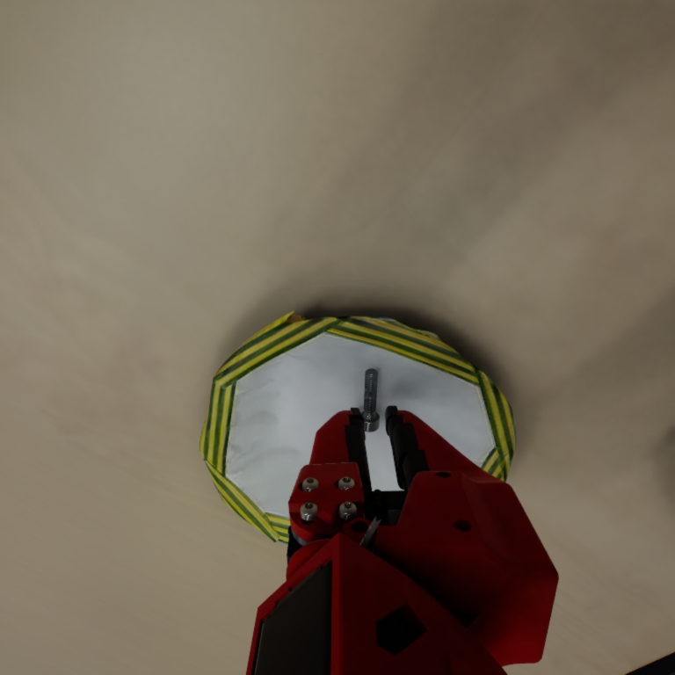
Between the surface at x=367, y=0 and the surface at x=309, y=235, the end effector is closest to the surface at x=309, y=235.
Laterally, the surface at x=587, y=227 lies away from the gripper tips by 9.5 cm to the right.
In the tool frame, the up-or-down offset from the tool line to the surface at x=587, y=227 is 8.2 cm up.
